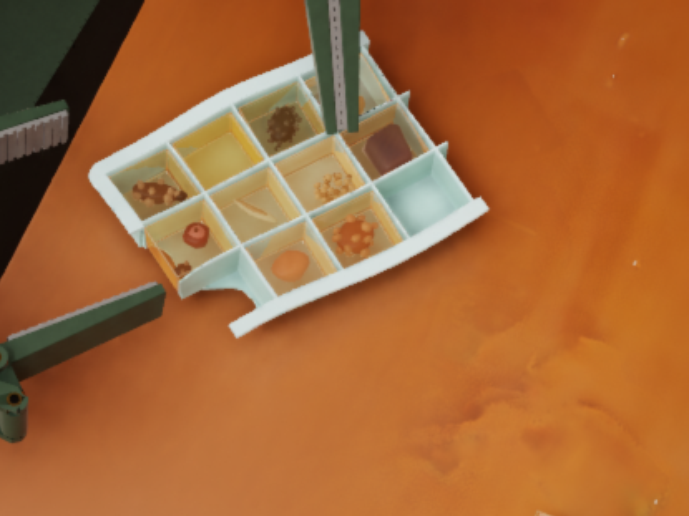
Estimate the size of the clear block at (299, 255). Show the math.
True size ≈ 3.1 cm
Edge pixels: (262, 274), (322, 244)
Size in the image = √((322 − 262)² + (274 − 244)²) = 67 px
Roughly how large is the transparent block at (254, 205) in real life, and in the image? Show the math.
True size ≈ 3.1 cm
Edge pixels: (226, 220), (285, 190)
Size in the image = √((285 − 226)² + (220 − 190)²) = 66 px
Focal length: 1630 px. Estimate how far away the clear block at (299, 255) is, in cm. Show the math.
Depth = focal length × true size ÷ size in the image = 1630 × 3.1 ÷ 67 = 75.4 cm
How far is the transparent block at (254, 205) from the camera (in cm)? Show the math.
Depth = focal length × true size ÷ size in the image = 1630 × 3.1 ÷ 66 = 76.6 cm
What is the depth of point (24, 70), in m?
1.25
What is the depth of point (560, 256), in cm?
74.9
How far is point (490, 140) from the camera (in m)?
0.77
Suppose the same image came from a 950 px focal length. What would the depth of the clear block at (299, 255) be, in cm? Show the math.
Depth = focal length × true size ÷ size in the image = 950 × 3.1 ÷ 67 = 44.0 cm
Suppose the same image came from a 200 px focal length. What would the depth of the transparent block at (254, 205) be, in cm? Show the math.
Depth = focal length × true size ÷ size in the image = 200 × 3.1 ÷ 66 = 9.4 cm
